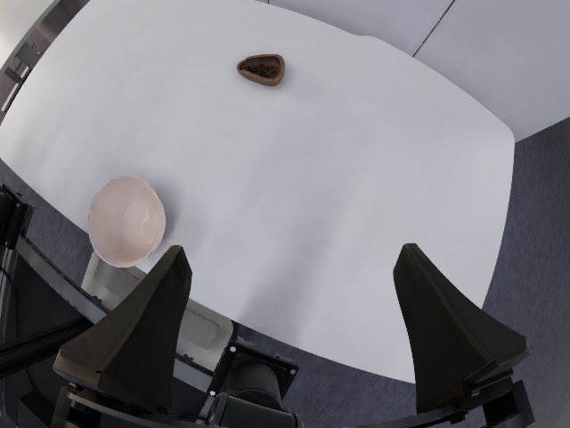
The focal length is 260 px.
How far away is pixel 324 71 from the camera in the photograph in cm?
49.5

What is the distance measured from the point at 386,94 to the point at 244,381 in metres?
0.576

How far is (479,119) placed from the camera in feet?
1.690

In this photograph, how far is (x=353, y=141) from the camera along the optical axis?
0.478m

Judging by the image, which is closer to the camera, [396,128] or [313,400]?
[396,128]

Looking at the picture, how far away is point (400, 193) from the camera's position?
0.472m

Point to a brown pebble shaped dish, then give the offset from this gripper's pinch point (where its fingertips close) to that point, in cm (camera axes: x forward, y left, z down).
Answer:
[272, 81], offset (33.9, 2.7, -27.1)

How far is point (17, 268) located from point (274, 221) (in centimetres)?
60.1

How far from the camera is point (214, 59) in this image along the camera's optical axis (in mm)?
484

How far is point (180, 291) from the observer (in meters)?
0.106

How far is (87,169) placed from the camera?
17.19 inches

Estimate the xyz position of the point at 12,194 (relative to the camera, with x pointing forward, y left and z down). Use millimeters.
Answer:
(344, 576, -41)

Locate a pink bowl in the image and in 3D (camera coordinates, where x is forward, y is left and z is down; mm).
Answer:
[115, 228], at (411, 309, 27)

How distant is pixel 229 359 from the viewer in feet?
1.149

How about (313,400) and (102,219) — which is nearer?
(102,219)

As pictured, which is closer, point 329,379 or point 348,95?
point 348,95

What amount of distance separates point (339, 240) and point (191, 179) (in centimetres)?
28.5

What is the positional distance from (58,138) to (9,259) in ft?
0.989

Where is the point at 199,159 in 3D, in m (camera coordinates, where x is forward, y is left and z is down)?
(0.454, 0.156, -0.099)
